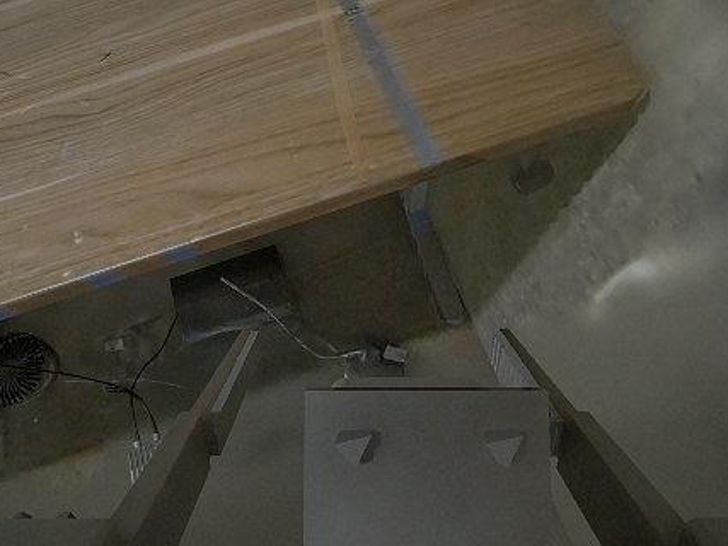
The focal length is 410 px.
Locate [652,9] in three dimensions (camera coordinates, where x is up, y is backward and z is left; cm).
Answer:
(22.9, -36.4, -25.0)

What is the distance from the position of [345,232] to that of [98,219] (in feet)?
3.213

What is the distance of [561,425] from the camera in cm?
11.4

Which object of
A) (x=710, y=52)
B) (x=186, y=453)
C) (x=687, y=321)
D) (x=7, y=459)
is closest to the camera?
(x=186, y=453)

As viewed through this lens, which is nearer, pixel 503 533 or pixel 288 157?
pixel 503 533

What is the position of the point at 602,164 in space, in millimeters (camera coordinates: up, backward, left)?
(125, -483, -275)

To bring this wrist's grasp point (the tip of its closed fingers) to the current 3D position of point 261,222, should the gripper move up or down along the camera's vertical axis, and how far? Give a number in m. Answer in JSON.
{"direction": "up", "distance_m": 0.072}

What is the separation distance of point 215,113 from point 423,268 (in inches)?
35.69

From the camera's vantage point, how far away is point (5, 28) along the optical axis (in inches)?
18.66

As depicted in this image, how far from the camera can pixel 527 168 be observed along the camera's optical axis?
641mm

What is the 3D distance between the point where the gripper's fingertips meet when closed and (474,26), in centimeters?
39.4

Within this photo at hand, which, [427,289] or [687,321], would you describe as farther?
[427,289]

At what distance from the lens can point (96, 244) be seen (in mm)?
359

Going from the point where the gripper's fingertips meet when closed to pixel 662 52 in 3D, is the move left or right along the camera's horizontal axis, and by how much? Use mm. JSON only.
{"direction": "right", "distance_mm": 257}

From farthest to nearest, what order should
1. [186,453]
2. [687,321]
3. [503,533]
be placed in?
1. [687,321]
2. [186,453]
3. [503,533]

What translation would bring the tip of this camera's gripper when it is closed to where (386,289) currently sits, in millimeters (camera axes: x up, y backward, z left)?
(-21, -1084, -62)

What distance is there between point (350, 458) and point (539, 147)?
63.6cm

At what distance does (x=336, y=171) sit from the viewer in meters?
0.370

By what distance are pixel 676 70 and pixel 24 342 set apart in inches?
61.92

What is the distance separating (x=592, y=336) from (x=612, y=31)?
0.402 m

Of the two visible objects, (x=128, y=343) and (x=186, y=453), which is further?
(x=128, y=343)

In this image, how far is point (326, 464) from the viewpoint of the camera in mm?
45

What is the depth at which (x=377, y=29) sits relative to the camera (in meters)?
0.431

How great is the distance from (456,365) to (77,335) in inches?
45.15

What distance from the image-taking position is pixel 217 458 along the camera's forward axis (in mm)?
1107

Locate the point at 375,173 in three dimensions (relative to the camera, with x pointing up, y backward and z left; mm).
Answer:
(88, -367, -10)

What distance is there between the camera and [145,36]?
45.2 centimetres
